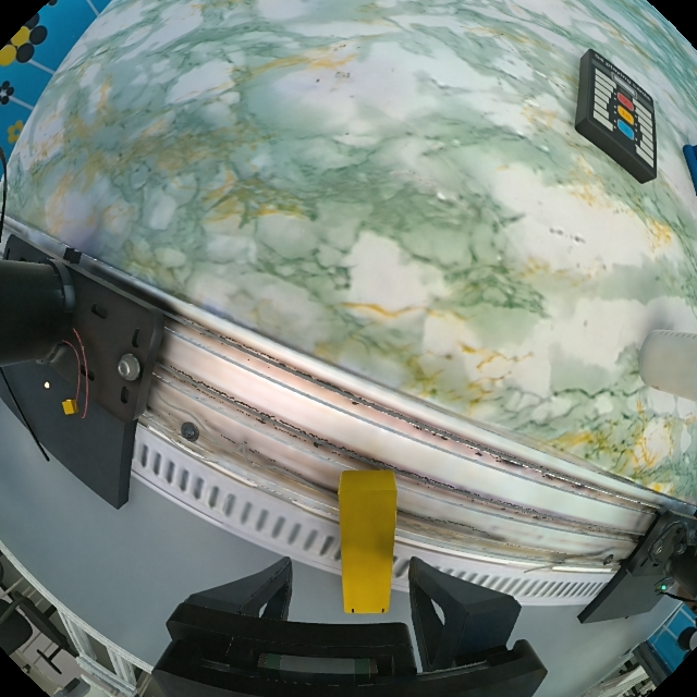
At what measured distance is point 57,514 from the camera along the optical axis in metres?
0.189

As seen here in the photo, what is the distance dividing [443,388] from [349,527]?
8.8 cm

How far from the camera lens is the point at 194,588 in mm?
185

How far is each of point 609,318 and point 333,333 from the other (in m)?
0.170

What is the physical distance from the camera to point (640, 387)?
15.2cm

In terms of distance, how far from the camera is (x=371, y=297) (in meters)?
0.155

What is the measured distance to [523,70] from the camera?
0.431ft

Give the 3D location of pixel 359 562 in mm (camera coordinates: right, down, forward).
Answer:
(6, 119, 148)

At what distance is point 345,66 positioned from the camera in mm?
139

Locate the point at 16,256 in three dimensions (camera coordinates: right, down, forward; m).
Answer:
(-0.258, -0.072, 0.140)

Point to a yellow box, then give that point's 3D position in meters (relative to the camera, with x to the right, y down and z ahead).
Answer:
(368,591), at (0.012, 0.146, 0.150)

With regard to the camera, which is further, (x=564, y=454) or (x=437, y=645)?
(x=564, y=454)

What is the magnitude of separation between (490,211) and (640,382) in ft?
0.525

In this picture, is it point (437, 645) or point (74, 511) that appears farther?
point (74, 511)

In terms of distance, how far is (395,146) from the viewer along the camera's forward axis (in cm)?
14.5

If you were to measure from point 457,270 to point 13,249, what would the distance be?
1.066ft

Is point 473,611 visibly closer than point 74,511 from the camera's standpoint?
Yes

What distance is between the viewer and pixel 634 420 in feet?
0.509
